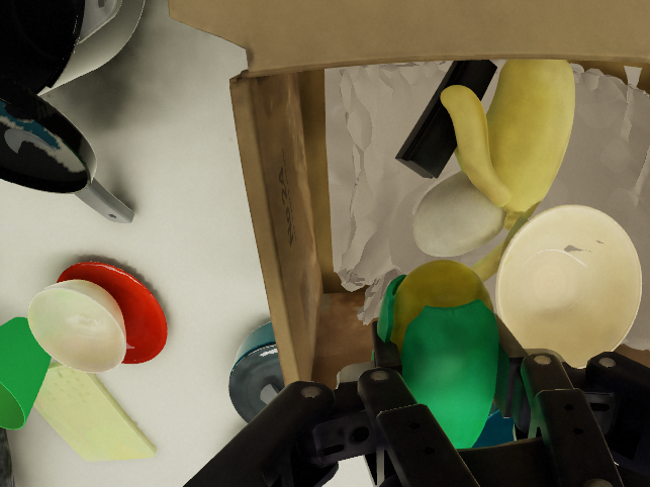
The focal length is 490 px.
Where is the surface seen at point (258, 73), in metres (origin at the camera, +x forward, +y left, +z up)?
(0.156, 0.022, 0.057)

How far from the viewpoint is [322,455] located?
118 mm

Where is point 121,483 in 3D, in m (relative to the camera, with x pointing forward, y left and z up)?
(0.493, 0.240, -0.285)

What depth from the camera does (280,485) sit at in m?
0.101

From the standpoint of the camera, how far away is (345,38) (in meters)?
0.149

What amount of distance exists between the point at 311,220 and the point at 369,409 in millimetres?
186

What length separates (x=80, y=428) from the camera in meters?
0.430

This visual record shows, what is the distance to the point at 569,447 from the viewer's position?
81 millimetres

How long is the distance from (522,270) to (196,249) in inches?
8.17

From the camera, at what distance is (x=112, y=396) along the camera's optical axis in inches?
16.10

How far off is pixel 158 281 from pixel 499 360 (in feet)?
0.866

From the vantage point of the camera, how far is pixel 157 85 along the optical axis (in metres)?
0.268

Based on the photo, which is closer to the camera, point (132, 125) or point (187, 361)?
point (132, 125)

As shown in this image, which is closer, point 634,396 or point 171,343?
point 634,396

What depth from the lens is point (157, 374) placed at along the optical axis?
1.271 ft

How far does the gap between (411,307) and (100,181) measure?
24.6 centimetres

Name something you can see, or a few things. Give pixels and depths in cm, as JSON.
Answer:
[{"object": "yellow toy food", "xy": [524, 135], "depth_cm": 20.0}, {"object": "cream bowl", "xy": [85, 308], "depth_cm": 34.8}]

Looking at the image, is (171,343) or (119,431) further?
(119,431)
